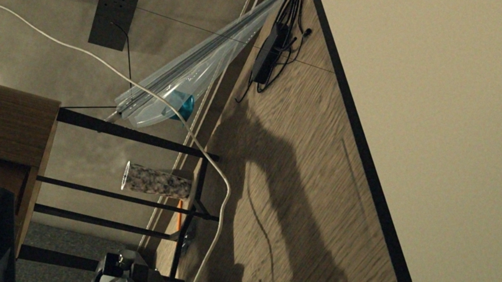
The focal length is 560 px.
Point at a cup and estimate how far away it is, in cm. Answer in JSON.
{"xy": [146, 180], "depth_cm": 165.6}
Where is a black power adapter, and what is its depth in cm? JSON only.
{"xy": [279, 42], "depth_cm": 118.4}
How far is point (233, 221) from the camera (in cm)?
121.8
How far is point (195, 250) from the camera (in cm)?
146.0
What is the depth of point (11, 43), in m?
1.423
